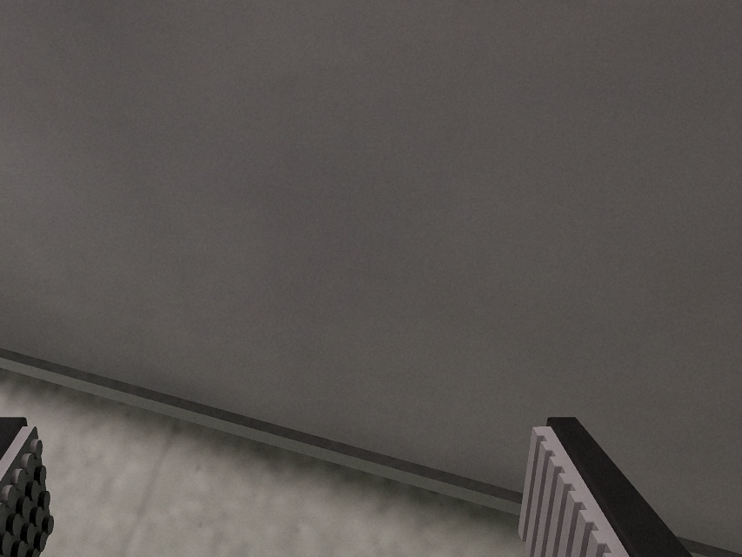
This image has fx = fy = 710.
Is point (655, 37) less than 0.09m from where the fingers end? Yes or no? -> No
Looking at the gripper, is point (204, 247) off to its left or its right? -> Left
Please estimate how far point (204, 247) lies ahead of the gripper tips along its pointing axis. -> Around 0.383m
In this picture, point (698, 336) is left of the gripper or right? -> Right
Would point (698, 336) remain out ahead of the end effector after it moves 0.5m forward? Yes or no? -> No
